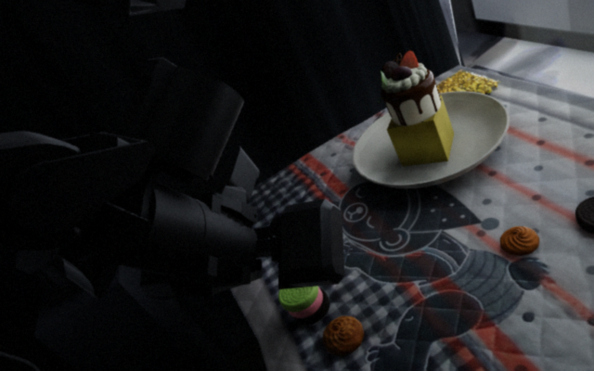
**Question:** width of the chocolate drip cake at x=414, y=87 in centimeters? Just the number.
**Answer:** 8.3

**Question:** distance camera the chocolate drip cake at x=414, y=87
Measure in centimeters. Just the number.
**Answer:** 51.1

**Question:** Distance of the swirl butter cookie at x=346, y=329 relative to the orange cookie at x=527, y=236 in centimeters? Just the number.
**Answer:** 18.5

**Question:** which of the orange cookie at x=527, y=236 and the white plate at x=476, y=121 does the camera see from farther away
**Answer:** white plate

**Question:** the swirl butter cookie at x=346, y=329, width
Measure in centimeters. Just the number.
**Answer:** 3.9

